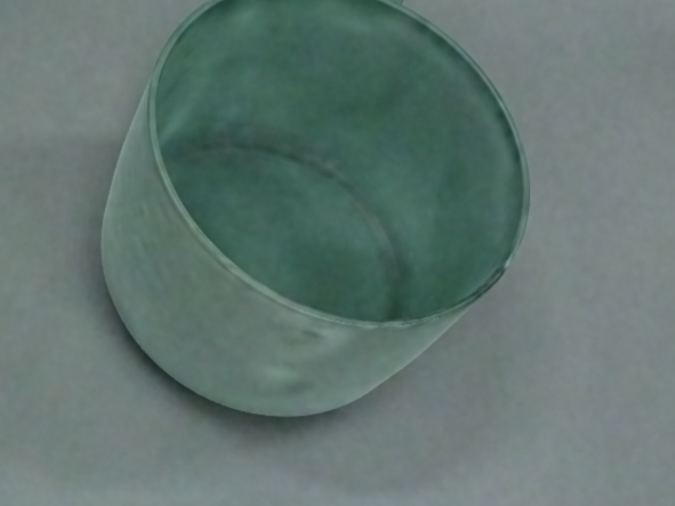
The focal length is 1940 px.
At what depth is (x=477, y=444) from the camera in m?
0.66

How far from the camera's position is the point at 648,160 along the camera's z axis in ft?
2.45

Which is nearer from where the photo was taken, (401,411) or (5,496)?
(5,496)

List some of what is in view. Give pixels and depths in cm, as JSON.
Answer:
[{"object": "green cup", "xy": [297, 112], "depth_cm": 67.1}]

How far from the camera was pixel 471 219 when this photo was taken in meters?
0.64

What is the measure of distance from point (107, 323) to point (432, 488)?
0.12 meters

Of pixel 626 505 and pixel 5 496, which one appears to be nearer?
pixel 5 496

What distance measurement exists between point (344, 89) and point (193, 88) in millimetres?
53

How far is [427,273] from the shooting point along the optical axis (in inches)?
25.97

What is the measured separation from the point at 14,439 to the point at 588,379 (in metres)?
0.21

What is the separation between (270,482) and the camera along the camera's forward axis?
622 mm

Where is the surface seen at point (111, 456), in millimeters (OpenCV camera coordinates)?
(-70, 63, 607)

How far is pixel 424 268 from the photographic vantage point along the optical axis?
662 mm

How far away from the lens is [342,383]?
602 millimetres

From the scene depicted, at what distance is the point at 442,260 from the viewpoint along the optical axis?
653 mm

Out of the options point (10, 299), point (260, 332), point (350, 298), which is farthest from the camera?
point (350, 298)

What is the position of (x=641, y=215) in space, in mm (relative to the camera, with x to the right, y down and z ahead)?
(115, -14, 732)

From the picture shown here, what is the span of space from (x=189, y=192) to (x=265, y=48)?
0.06m
